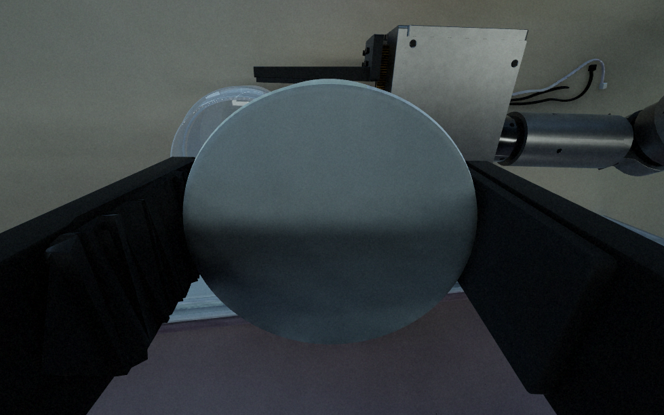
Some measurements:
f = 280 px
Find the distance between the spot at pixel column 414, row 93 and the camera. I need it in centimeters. ~19.2 cm
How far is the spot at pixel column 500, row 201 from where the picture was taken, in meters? ~0.056 m
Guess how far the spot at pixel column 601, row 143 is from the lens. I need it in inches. ~8.3 in
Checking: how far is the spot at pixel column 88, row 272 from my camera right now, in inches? ~1.5 in
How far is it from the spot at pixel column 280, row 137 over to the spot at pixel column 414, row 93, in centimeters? ~16.4 cm
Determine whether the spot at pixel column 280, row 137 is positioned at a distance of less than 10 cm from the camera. yep
